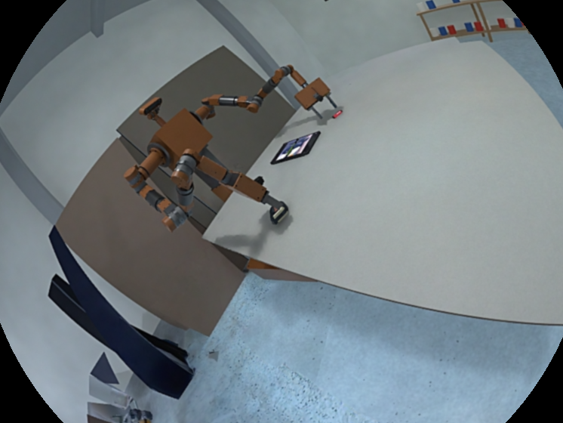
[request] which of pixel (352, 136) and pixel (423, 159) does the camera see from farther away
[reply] Pixel (352, 136) is the farther one.
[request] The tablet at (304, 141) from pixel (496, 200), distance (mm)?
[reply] Close to 827 mm.
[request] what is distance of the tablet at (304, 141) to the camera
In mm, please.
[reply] Approximately 956 mm.
